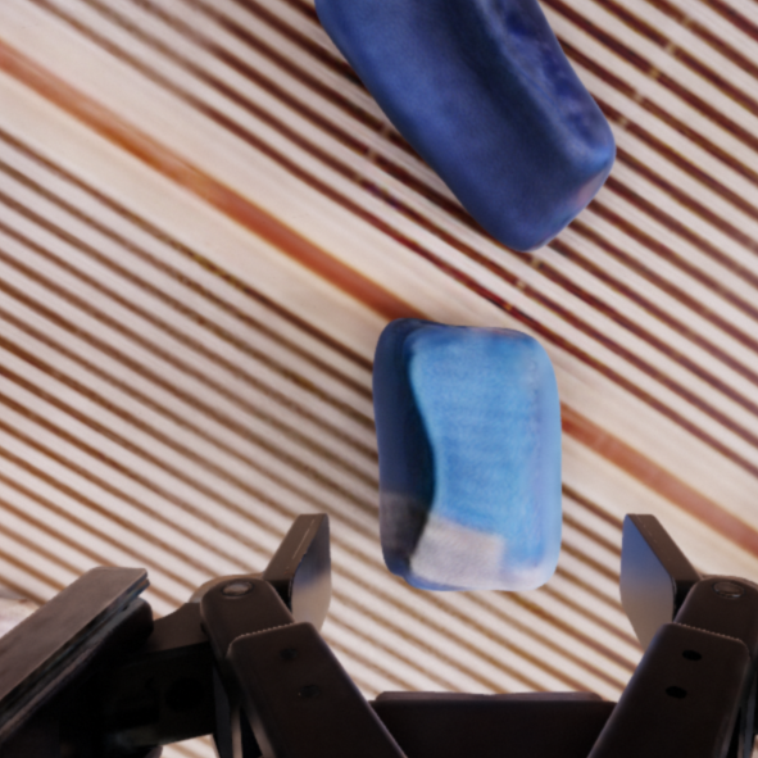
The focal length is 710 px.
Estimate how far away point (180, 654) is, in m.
0.11
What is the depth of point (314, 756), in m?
0.07
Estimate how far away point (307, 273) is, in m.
0.23
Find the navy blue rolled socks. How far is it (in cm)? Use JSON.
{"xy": [480, 125], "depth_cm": 18.0}
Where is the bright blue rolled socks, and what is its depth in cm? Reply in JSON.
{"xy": [498, 504], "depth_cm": 19.3}
